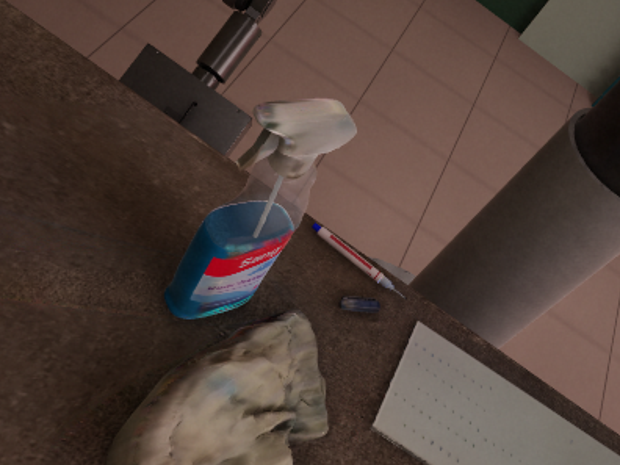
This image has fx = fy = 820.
What's the range from the camera to the blue spray bottle @ (223, 246) (cm)?
About 64.8 centimetres.

Which is nearer in depth, pixel (115, 154) or the crumpled rag @ (168, 454)?
The crumpled rag @ (168, 454).

How far does the white marker @ (328, 238) sit from the blue spray bottle @ (223, 246) (cm)?
About 22.9 centimetres.

